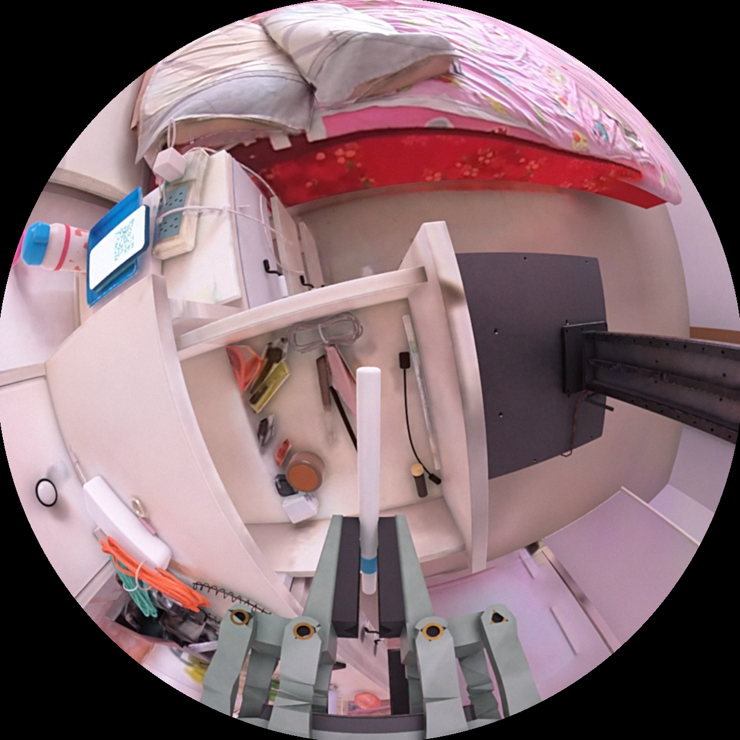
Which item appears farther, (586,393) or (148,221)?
(586,393)

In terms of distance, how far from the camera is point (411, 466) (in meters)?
0.286

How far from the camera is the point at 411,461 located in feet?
0.955

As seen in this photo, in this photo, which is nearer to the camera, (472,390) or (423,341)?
(472,390)

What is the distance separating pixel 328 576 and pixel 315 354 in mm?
226

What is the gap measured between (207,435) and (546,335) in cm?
68.0

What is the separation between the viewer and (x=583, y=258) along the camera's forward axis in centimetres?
46.9

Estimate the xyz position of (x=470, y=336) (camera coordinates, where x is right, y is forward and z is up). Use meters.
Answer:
(0.065, 0.156, 0.021)

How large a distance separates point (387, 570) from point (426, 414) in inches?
8.40

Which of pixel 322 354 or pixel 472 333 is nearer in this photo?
pixel 472 333

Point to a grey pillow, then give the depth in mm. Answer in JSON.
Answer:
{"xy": [344, 81], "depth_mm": 256}

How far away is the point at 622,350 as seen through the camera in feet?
1.188

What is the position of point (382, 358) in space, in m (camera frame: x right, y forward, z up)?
(0.013, 0.272, 0.013)

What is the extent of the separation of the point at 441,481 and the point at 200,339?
11.78 inches

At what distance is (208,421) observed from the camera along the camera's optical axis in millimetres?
281

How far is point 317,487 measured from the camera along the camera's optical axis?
0.867ft

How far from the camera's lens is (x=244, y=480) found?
0.294 meters

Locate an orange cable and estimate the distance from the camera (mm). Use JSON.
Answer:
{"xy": [173, 583], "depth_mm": 120}

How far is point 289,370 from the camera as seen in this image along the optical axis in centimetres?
27.0
